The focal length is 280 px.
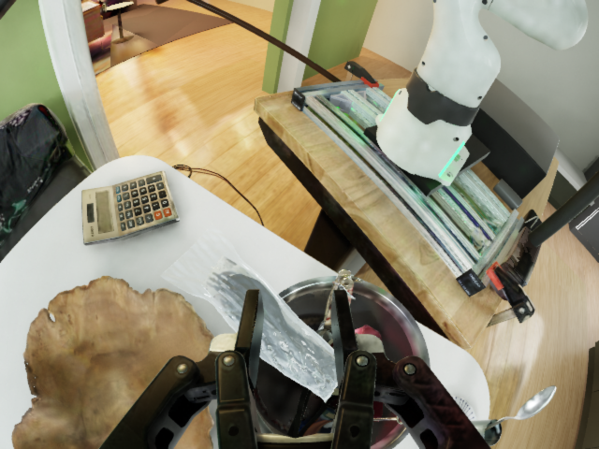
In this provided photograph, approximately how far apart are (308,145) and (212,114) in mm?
1459

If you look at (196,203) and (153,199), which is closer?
(153,199)

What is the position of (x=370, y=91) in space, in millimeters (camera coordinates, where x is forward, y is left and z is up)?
(593, -167, 315)

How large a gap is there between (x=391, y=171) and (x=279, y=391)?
1.183 ft

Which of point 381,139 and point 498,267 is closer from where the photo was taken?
point 498,267

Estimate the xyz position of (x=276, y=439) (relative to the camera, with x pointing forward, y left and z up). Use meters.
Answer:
(0.072, 0.008, -0.071)

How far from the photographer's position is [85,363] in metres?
0.221

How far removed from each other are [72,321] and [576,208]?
0.728 metres

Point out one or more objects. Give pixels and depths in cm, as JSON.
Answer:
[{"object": "silver calculator", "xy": [152, 196], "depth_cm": 36.9}, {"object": "teaspoon", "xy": [530, 410], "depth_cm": 16.3}]

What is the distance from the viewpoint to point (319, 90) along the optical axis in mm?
557

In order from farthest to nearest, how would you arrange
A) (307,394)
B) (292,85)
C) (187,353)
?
(292,85), (187,353), (307,394)

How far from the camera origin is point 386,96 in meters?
0.592

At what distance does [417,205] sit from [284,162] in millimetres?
286

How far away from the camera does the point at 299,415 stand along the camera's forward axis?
210 millimetres

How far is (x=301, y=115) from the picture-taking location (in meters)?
0.534

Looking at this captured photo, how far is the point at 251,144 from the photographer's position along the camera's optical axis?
1573 millimetres

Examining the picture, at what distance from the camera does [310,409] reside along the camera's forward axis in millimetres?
266

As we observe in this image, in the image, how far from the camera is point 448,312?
352 mm
